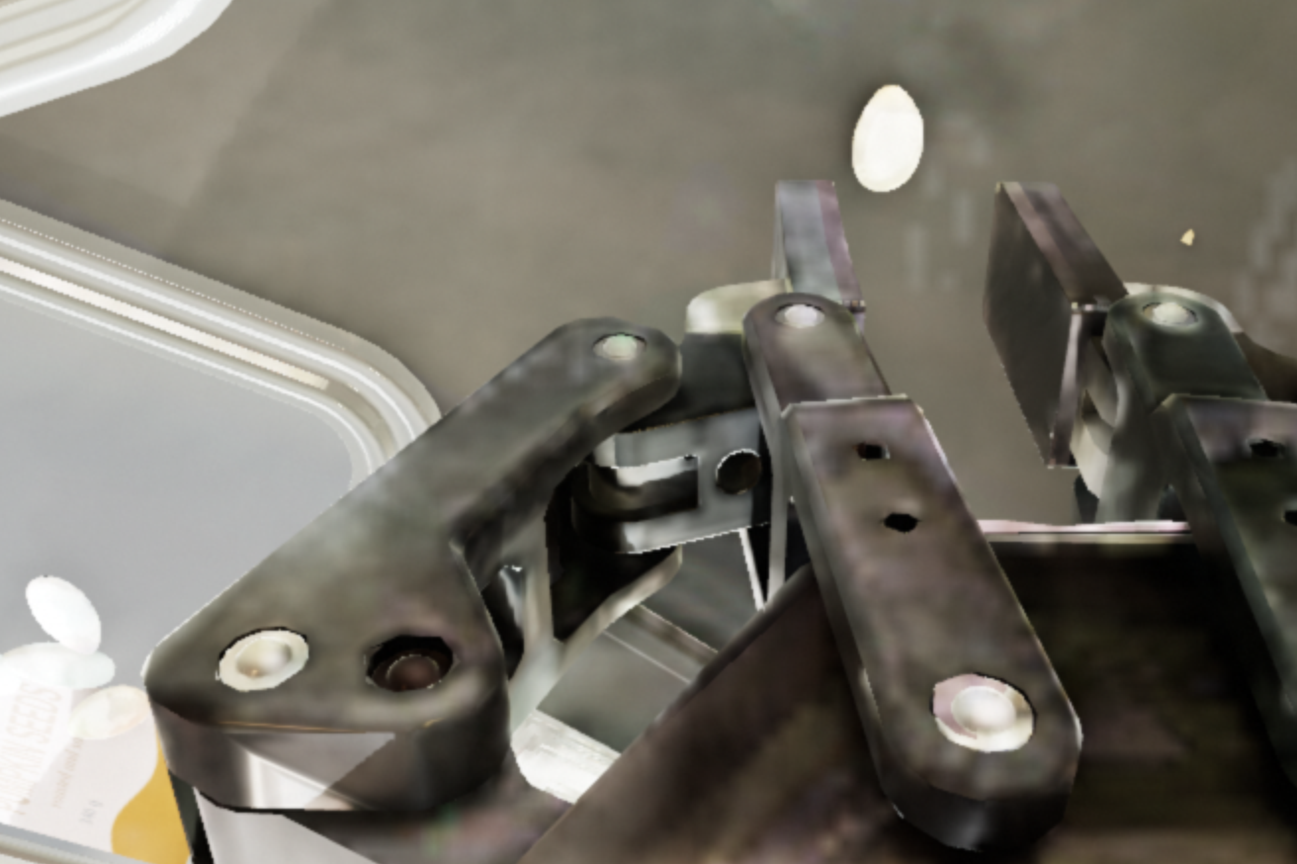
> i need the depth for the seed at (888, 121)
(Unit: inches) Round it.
The camera is 8 in from the seed at (888, 121).
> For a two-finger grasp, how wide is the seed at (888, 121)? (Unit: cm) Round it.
roughly 1 cm
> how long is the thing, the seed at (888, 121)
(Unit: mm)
It's 18 mm long.
